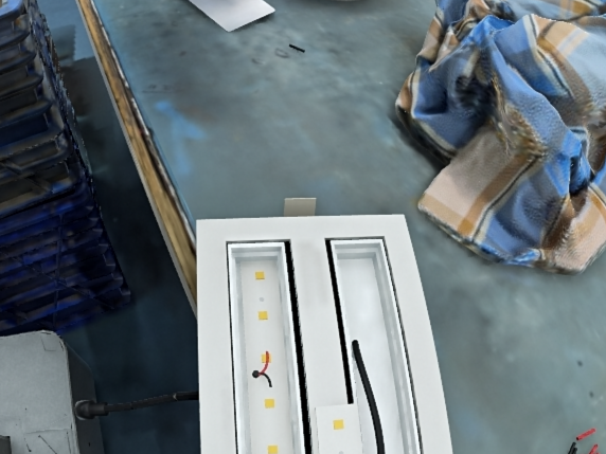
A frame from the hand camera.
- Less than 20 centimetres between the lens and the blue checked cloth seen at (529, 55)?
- no
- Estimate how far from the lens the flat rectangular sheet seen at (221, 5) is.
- about 37.7 centimetres
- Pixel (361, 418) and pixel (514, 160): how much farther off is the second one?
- about 8.7 centimetres
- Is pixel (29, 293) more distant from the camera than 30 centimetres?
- yes
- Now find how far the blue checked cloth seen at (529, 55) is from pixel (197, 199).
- about 21.2 centimetres
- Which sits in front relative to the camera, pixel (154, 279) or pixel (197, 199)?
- pixel (197, 199)
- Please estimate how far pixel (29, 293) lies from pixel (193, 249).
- about 74.8 centimetres
